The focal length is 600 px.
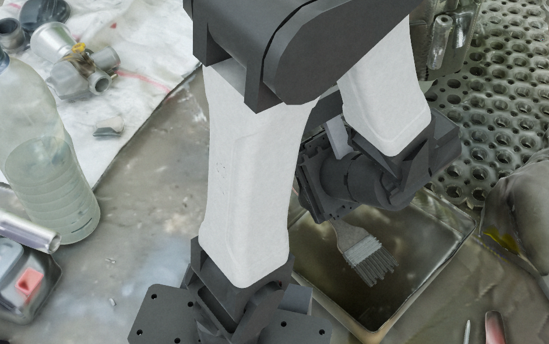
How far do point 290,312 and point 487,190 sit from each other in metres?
0.39

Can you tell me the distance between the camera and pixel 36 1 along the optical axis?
3.713ft

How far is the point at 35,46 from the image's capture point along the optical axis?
1031mm

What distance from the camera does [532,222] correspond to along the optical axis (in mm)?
786

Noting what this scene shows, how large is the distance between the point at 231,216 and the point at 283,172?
0.171 ft

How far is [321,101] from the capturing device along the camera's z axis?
2.111 ft

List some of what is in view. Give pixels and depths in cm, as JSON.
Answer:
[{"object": "flat paintbrush", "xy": [361, 247], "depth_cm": 74.3}, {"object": "large green plastic bottle", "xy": [29, 148], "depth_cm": 68.1}]

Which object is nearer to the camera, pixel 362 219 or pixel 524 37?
pixel 362 219

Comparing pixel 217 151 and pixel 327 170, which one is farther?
pixel 327 170

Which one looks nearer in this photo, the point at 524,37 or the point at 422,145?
the point at 422,145

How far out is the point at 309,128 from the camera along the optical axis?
0.64m

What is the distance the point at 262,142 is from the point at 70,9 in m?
0.89

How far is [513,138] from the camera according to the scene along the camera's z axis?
3.024 ft

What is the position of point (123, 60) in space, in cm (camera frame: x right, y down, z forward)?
(-26.4, -19.5, 106.4)

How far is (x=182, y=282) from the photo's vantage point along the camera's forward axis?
2.180 feet

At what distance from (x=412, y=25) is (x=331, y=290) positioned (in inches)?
14.55

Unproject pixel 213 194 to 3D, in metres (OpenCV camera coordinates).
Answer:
(-0.045, 0.016, 0.453)

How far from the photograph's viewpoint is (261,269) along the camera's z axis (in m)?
0.49
